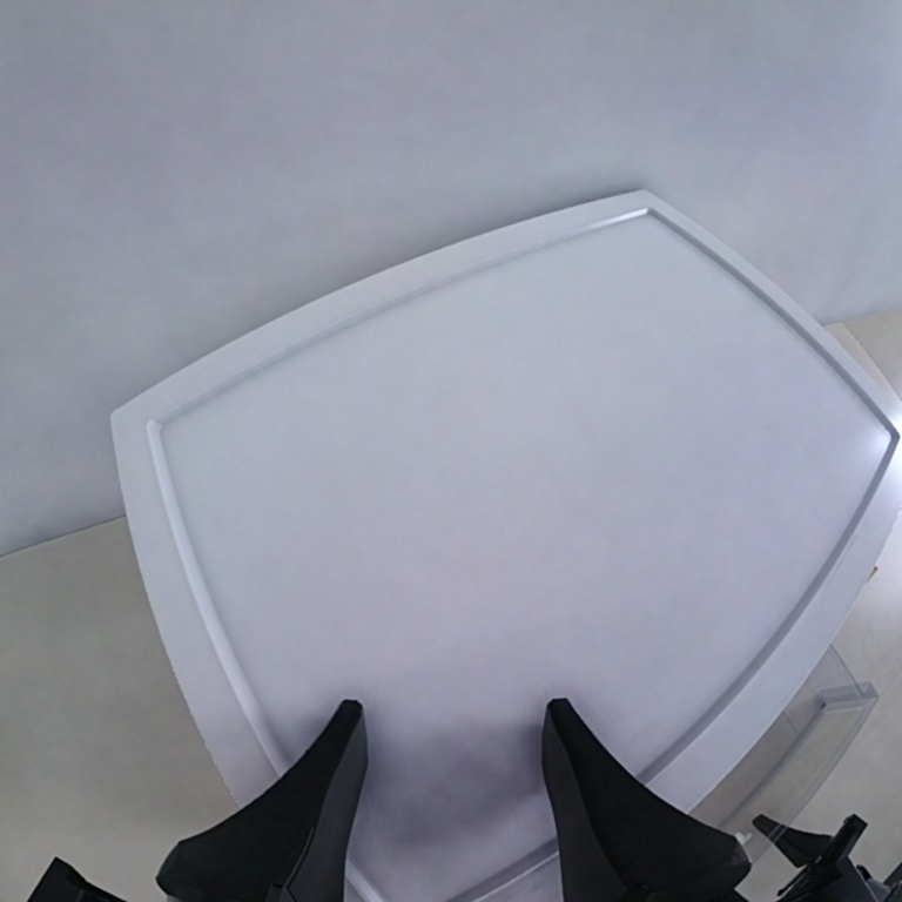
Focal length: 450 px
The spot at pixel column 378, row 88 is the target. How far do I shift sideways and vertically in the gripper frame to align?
3.6 cm left, 23.5 cm up
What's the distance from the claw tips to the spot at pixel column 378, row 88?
~26.2 cm
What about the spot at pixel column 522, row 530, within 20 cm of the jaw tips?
yes
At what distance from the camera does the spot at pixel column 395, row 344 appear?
~18.5 cm
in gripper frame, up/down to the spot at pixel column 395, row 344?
10.3 cm up
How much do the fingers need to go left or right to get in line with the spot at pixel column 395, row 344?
2.4 cm left
